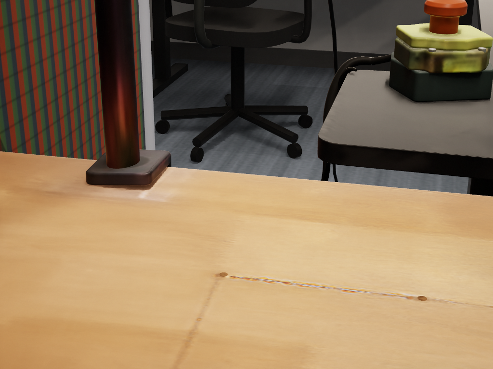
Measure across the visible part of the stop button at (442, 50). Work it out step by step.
Real span ≈ 9.1 cm
Endpoints: (394, 50), (489, 50)
Span in the image = 489 − 394 = 95 px
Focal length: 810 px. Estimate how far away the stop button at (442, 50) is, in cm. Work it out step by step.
Depth = focal length × real span ÷ span in the image = 810 × 9.1 ÷ 95 = 77.6 cm
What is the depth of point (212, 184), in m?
0.54
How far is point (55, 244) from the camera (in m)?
0.46
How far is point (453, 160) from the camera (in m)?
0.64
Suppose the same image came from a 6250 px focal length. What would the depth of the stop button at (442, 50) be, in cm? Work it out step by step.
Depth = focal length × real span ÷ span in the image = 6250 × 9.1 ÷ 95 = 598.7 cm
